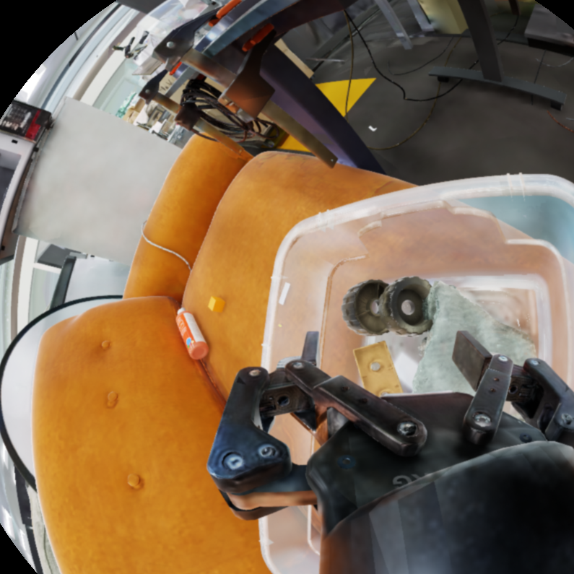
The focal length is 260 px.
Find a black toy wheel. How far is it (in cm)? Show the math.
Location: (416, 321)
Edges: (404, 276), (406, 336)
Size in pixels = √((406 − 404)² + (336 − 276)²) = 60 px
Real size ≈ 5.8 cm
Depth = focal length × real size ÷ size in pixels = 260 × 5.8 ÷ 60 = 25.1 cm
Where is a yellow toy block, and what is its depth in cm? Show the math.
Location: (384, 377)
Edges: (369, 344), (384, 392)
Size in pixels = √((384 − 369)² + (392 − 344)²) = 50 px
Real size ≈ 5.8 cm
Depth = focal length × real size ÷ size in pixels = 260 × 5.8 ÷ 50 = 30.2 cm
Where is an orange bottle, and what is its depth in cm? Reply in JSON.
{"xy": [192, 345], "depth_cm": 54.2}
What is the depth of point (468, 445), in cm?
6.7
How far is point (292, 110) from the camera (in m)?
0.347
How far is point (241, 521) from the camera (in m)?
0.292
